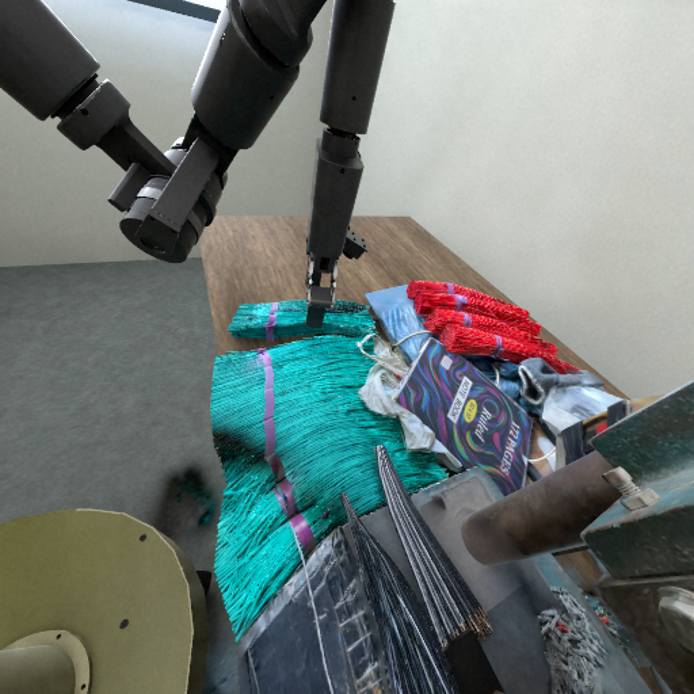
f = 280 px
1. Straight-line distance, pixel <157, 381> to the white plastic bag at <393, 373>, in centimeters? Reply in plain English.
Around 116.5cm.
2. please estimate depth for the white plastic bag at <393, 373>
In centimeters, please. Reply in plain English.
That's 46.6cm.
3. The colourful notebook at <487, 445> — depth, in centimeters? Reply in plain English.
41.4cm.
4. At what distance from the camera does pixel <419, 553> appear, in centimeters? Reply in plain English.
27.2cm.
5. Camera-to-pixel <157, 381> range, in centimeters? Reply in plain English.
120.4cm.
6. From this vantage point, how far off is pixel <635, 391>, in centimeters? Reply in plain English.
Somewhere near 63.1cm.
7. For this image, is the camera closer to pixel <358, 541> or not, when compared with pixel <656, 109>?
Yes.
